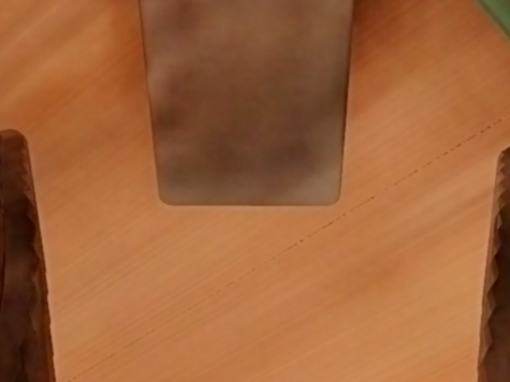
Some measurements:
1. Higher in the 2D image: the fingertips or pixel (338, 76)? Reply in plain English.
Pixel (338, 76) is higher in the 2D image.
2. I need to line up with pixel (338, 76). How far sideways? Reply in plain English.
To line the gripper up with pixel (338, 76), it needs to move 0.7 inches to the right.
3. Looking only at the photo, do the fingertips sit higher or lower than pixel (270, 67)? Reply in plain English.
In the photo, the fingertips appear lower than pixel (270, 67).
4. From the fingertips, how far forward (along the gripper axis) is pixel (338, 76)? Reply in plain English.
The axial distance from the jaws to pixel (338, 76) is 2.2 inches.
